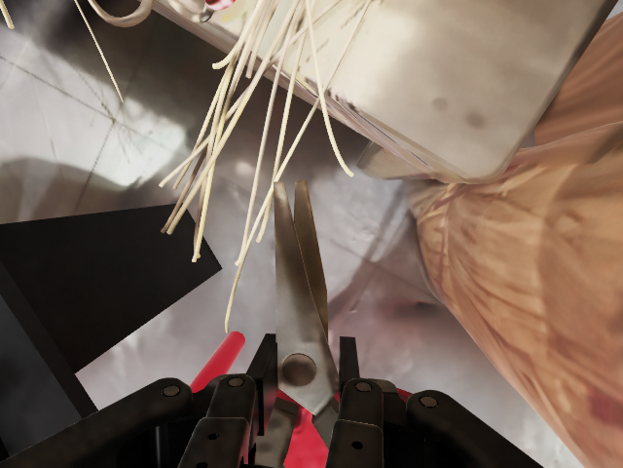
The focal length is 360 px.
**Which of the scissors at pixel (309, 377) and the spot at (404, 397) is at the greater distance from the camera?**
The spot at (404, 397).

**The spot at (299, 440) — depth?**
48.5 centimetres.

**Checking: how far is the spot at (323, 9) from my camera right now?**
17.4 centimetres.

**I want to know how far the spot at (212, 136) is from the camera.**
17.9 centimetres.

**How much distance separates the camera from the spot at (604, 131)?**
29.5 centimetres.

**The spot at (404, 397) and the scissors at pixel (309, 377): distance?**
39.7 centimetres.

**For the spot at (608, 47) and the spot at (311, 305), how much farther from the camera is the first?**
24.9 centimetres.

